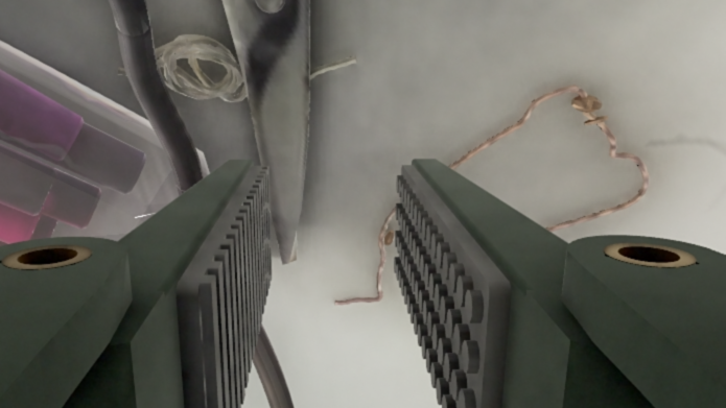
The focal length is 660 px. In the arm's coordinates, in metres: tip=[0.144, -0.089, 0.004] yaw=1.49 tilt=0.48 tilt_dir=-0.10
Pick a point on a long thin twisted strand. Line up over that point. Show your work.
Long thin twisted strand: pixel (592, 101)
Where the gripper would land: (331, 125)
Offset right in the image ≈ 0.054 m
Offset up in the image ≈ 0.008 m
Image right, in the arm's axes = (cos(yaw), sin(yaw)) = (cos(1.49), sin(1.49)) = (0.081, 0.997)
Image up, in the arm's axes = (-sin(yaw), cos(yaw)) = (-0.997, 0.081)
Move = offset right × image right + offset up × image up = 0.054 × (0.081, 0.997) + 0.008 × (-0.997, 0.081) = (-0.004, 0.054) m
Goal = tip + move = (0.144, -0.089) + (-0.004, 0.054) = (0.140, -0.035) m
Length of the move = √((-0.004)² + 0.054²) = 0.054 m
Already lined up (within 0.02 m)? 0.054 ≥ 0.02, so no
